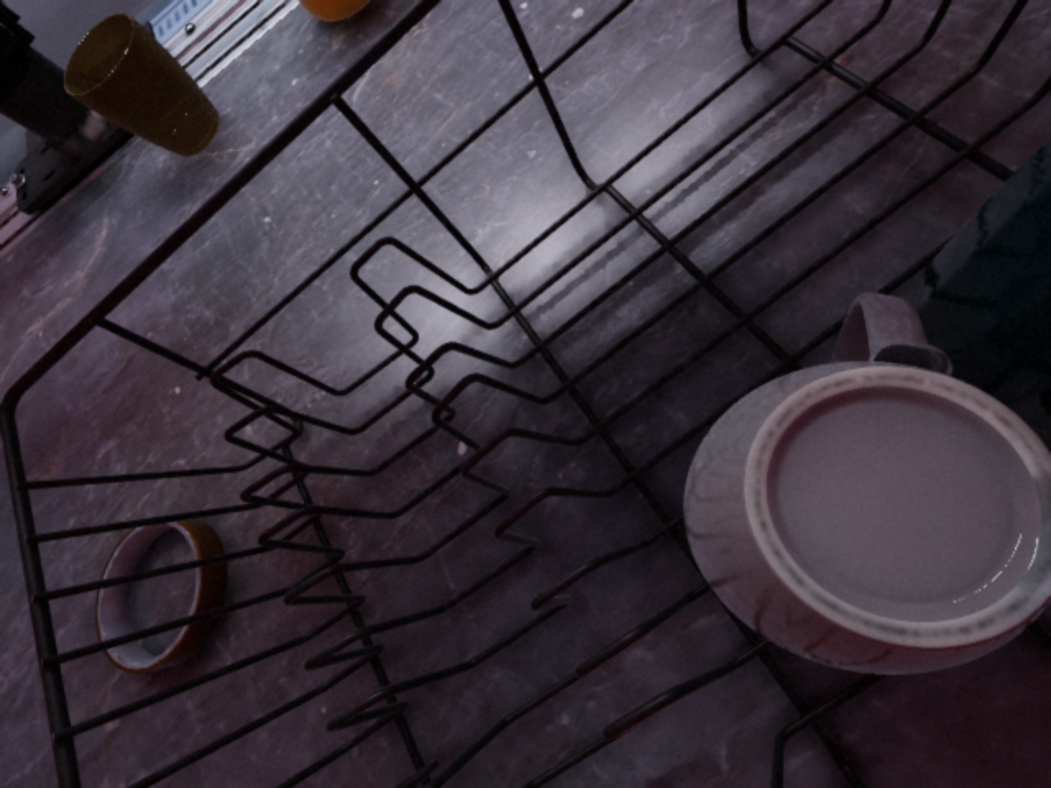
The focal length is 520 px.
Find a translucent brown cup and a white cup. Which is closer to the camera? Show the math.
Translucent brown cup: at (165, 99), depth ≈ 38.9 cm
White cup: at (897, 514), depth ≈ 9.6 cm
Comparison: 9.6 < 38.9
Closer: white cup
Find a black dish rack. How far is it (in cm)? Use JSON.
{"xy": [621, 728], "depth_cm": 14.2}
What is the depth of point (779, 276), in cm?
24.4
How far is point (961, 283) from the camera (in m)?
0.16
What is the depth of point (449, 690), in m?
0.24
